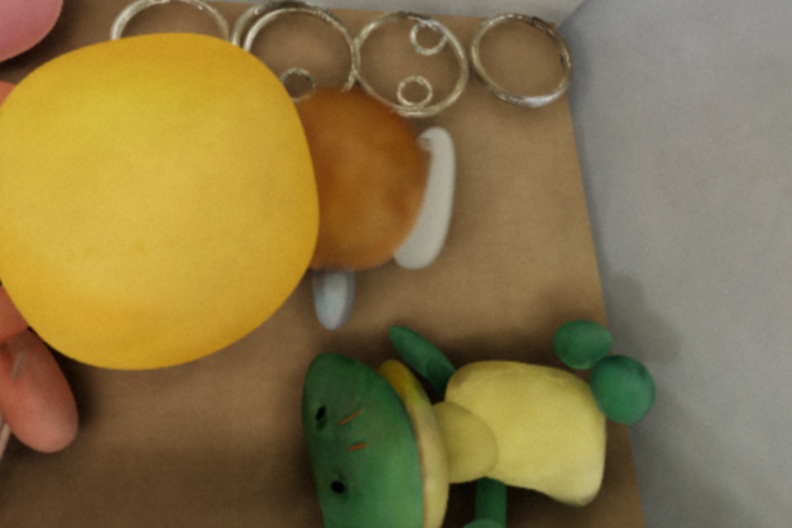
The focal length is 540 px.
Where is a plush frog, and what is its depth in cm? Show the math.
Location: (411, 455)
Opposite edges: (313, 477), (602, 468)
Span in the image = sqrt((602 - 313)**2 + (477 - 468)**2) = 289 px
Physical span ~ 5.8 cm
Depth = focal length * physical span / span in the image = 540 * 5.8 / 289 = 10.8 cm
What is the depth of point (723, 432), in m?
0.114
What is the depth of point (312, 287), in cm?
13.8
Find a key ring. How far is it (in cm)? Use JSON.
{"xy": [255, 12], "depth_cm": 16.3}
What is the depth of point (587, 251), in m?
0.152
